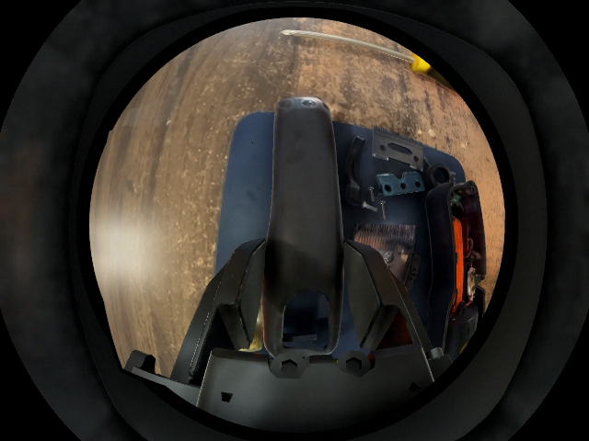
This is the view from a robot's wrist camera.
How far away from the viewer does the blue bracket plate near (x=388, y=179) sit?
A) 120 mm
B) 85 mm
A)
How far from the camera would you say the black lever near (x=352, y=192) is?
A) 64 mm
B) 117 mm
B)
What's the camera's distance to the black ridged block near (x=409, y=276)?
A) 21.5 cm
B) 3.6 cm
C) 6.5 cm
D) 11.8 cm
D)
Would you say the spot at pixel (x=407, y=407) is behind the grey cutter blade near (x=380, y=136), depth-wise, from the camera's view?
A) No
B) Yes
A)
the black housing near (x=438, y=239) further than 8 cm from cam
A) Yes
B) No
A)
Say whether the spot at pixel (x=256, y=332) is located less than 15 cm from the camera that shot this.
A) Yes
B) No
A)
